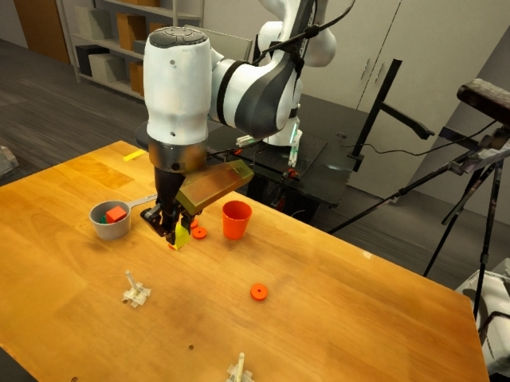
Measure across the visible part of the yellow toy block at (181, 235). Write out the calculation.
Physical size ≈ 4.3 cm
Opposite edges: (178, 248), (184, 227)
Apparent size = √((184 − 178)² + (248 − 227)²) = 22 px
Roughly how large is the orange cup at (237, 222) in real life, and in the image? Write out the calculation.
Physical size ≈ 10.4 cm
Opposite edges: (237, 200), (237, 240)
Apparent size = 240 − 200 = 40 px
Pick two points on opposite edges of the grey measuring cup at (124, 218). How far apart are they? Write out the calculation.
Physical size ≈ 8.0 cm
Opposite edges: (122, 201), (127, 233)
Apparent size = √((127 − 122)² + (233 − 201)²) = 32 px
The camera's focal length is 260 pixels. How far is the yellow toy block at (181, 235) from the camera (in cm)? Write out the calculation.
Depth = focal length × physical size / apparent size = 260 × 4.3 / 22 = 50.8 cm
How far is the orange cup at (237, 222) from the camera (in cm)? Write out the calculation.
Depth = focal length × physical size / apparent size = 260 × 10.4 / 40 = 67.6 cm
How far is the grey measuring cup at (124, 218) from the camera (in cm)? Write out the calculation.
Depth = focal length × physical size / apparent size = 260 × 8.0 / 32 = 65.0 cm
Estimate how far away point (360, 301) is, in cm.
59.3
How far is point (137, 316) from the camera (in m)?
0.485
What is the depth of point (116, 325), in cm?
46.7
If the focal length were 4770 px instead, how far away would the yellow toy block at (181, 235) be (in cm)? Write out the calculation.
Depth = focal length × physical size / apparent size = 4770 × 4.3 / 22 = 932.3 cm
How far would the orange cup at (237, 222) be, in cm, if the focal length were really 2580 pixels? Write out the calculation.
Depth = focal length × physical size / apparent size = 2580 × 10.4 / 40 = 670.8 cm
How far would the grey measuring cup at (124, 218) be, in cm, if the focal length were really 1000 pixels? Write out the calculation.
Depth = focal length × physical size / apparent size = 1000 × 8.0 / 32 = 250.0 cm
